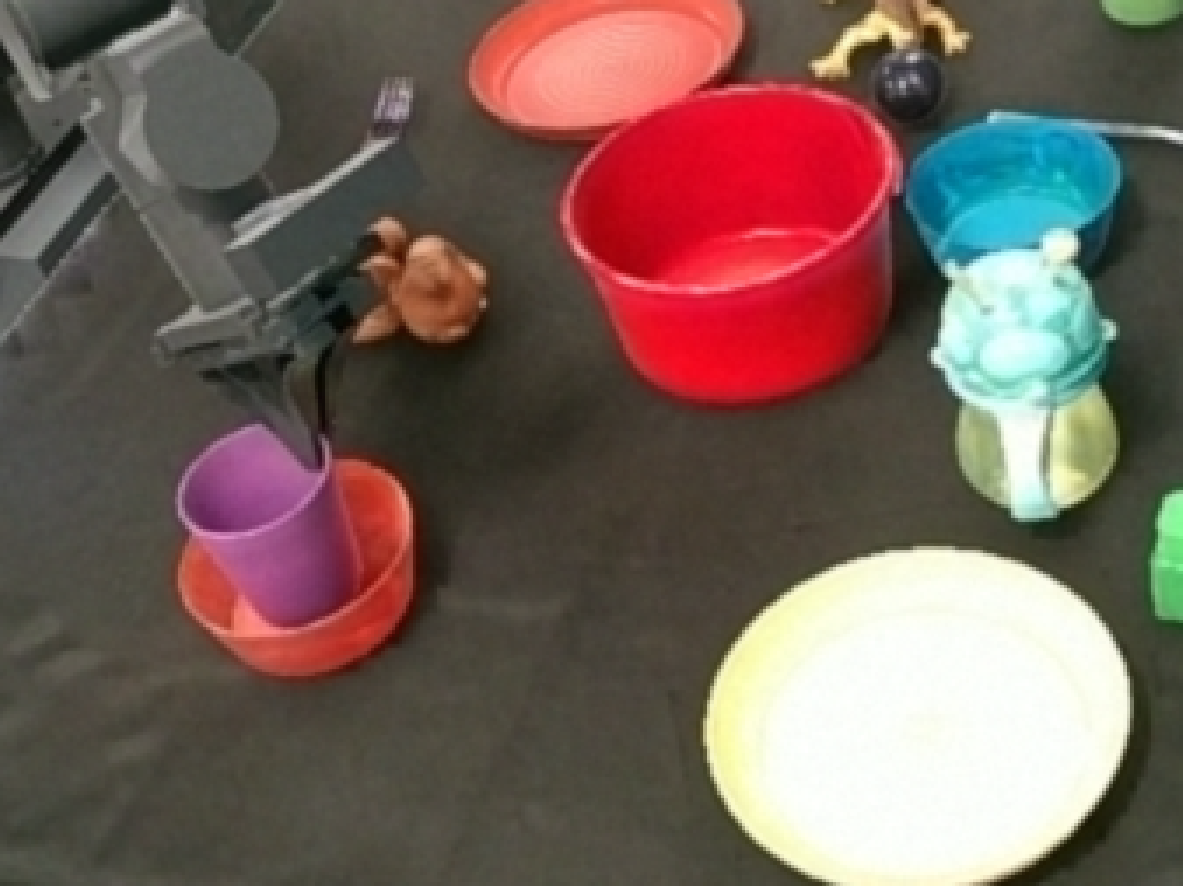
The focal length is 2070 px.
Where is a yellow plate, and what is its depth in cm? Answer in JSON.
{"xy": [957, 674], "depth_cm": 92.4}
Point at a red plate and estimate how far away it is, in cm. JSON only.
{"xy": [554, 47], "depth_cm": 141.1}
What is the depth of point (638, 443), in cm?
109.0
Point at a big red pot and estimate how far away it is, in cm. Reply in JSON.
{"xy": [722, 211], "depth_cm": 119.7}
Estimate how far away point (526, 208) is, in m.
1.276
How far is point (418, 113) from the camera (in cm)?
138.6
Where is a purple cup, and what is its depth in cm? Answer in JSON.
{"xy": [236, 488], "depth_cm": 101.9}
